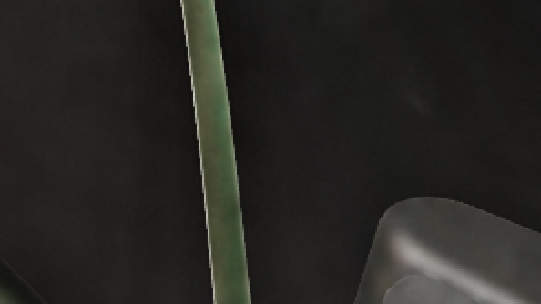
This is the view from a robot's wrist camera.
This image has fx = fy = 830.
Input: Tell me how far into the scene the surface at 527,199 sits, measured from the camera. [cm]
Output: about 12.2 cm
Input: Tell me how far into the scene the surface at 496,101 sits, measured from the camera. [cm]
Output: about 11.9 cm
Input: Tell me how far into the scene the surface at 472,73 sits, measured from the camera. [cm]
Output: about 11.8 cm
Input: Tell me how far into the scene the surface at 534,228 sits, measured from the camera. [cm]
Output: about 12.2 cm
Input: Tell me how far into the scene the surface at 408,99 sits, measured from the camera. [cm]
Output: about 11.9 cm
